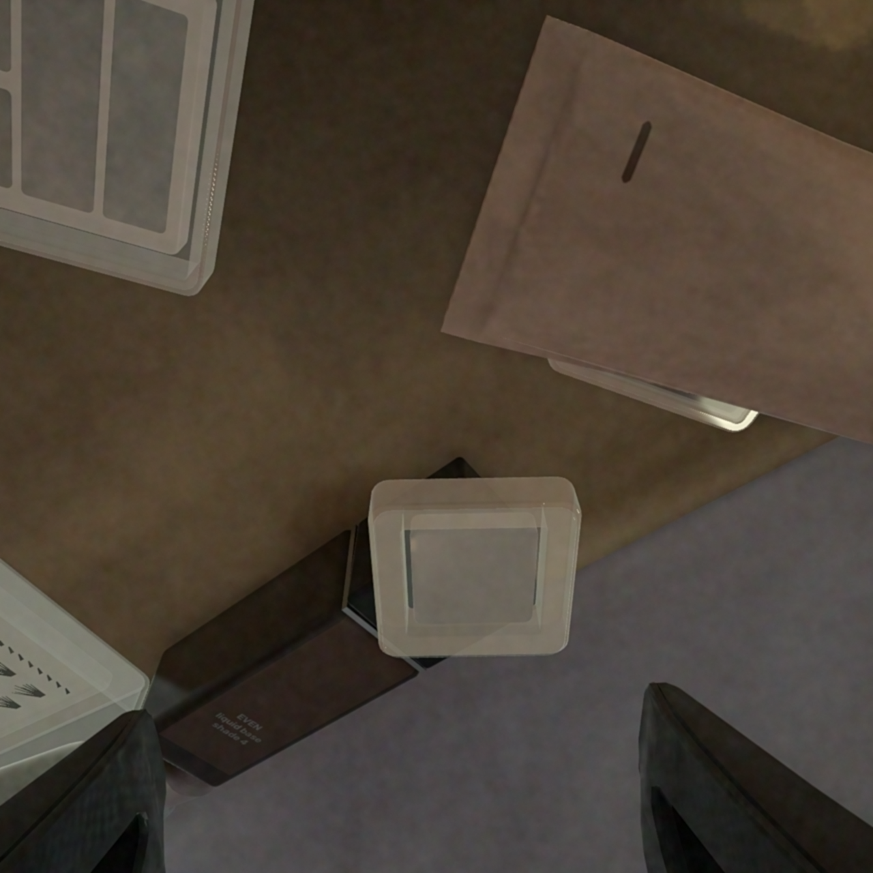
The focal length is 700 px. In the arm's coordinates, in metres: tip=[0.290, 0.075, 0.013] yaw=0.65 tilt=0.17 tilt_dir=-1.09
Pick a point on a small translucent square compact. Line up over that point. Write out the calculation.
Small translucent square compact: at (471, 536)
Where the gripper would land: (406, 398)
Error right in the picture ≈ 0.013 m
Error up in the picture ≈ -0.009 m
Picture right, in the arm's axes = (cos(yaw), sin(yaw)) = (cos(0.65), sin(0.65)) = (0.796, 0.605)
Picture up, in the arm's axes = (-sin(yaw), cos(yaw)) = (-0.605, 0.796)
Move = error right · picture right + error up · picture up = 0.013 · (0.796, 0.605) + (-0.009) · (-0.605, 0.796) = (0.016, 0.001) m
Goal = tip + move = (0.290, 0.075) + (0.016, 0.001) = (0.306, 0.076) m
Length of the move = √(0.016² + 0.001²) = 0.016 m
Lined up before moving (within 0.02 m)? 0.016 < 0.02, so yes
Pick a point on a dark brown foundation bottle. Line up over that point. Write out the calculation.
Dark brown foundation bottle: at (244, 678)
Where the gripper would land: (406, 398)
Error right in the picture ≈ -0.042 m
Error up in the picture ≈ -0.061 m
Picture right, in the arm's axes = (cos(yaw), sin(yaw)) = (cos(0.65), sin(0.65)) = (0.796, 0.605)
Picture up, in the arm's axes = (-sin(yaw), cos(yaw)) = (-0.605, 0.796)
Move = error right · picture right + error up · picture up = -0.042 · (0.796, 0.605) + (-0.061) · (-0.605, 0.796) = (0.003, -0.074) m
Goal = tip + move = (0.290, 0.075) + (0.003, -0.074) = (0.293, 0.001) m
Length of the move = √(0.003² + (-0.074)²) = 0.074 m
Lined up before moving (within 0.02 m)? 0.074 ≥ 0.02, so no
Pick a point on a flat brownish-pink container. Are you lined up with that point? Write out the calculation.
Flat brownish-pink container: at (640, 168)
Where the gripper would land: (406, 398)
Error right in the picture ≈ 0.040 m
Error up in the picture ≈ 0.059 m
Picture right, in the arm's axes = (cos(yaw), sin(yaw)) = (cos(0.65), sin(0.65)) = (0.796, 0.605)
Picture up, in the arm's axes = (-sin(yaw), cos(yaw)) = (-0.605, 0.796)
Move = error right · picture right + error up · picture up = 0.040 · (0.796, 0.605) + 0.059 · (-0.605, 0.796) = (-0.004, 0.071) m
Goal = tip + move = (0.290, 0.075) + (-0.004, 0.071) = (0.286, 0.146) m
Length of the move = √((-0.004)² + 0.071²) = 0.071 m
Lined up (within 0.02 m)? 0.071 ≥ 0.02, so no
